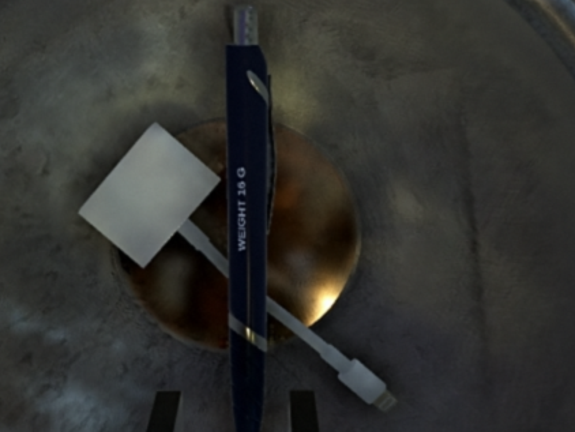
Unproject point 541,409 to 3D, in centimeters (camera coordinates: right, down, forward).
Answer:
(6.8, 5.2, 18.6)

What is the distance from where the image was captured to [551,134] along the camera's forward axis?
166mm

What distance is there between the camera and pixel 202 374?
230 mm

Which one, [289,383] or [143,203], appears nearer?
[143,203]

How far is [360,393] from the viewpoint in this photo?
21.5 cm

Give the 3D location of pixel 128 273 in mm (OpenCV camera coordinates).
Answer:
(-53, 19, 222)

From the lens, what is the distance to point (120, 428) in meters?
0.217

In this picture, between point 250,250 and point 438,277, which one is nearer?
point 250,250

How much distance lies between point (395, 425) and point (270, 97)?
111mm

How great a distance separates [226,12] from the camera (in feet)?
0.597

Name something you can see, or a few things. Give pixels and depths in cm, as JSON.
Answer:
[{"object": "small white block", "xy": [145, 196], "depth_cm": 20.1}, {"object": "dark blue pen", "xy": [250, 203], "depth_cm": 18.7}]

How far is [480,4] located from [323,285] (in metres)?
0.110

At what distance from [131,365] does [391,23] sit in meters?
0.137

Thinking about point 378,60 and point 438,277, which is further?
point 438,277

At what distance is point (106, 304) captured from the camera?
0.727 feet

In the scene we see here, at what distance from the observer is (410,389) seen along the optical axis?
218 millimetres

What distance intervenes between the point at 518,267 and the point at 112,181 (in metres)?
0.121

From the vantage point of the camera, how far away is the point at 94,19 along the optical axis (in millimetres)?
172
